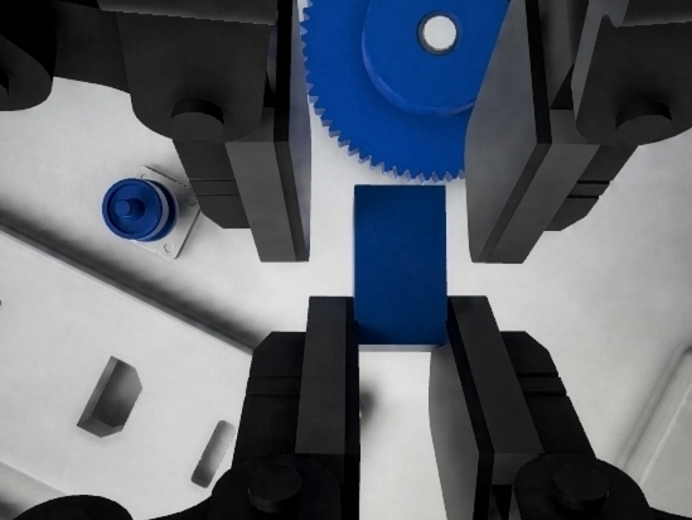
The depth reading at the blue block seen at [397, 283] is 0.110 metres.
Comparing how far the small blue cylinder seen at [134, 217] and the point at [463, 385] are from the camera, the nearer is the point at [463, 385].
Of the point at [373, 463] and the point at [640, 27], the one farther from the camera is the point at [373, 463].
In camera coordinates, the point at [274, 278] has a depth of 0.209 metres.
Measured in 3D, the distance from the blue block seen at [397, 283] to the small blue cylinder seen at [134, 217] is 0.090 metres.
